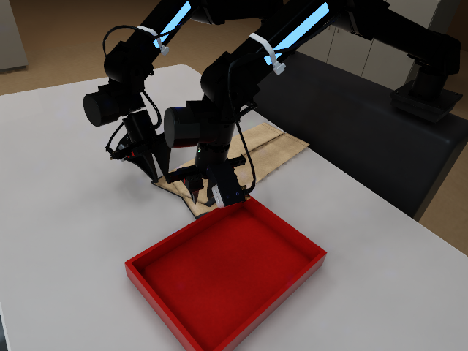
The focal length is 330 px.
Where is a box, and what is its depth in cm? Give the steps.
Location: (202, 304)
Opposite edges: (193, 221), (268, 316)
Size in pixels = √((268 - 193)² + (316 - 221)²) = 121 px
True size ≈ 22.1 cm
Depth = focal length × true size / size in pixels = 330 × 22.1 / 121 = 60.3 cm
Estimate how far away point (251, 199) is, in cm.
71.0
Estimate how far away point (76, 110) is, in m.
1.015
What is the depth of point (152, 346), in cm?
49.8
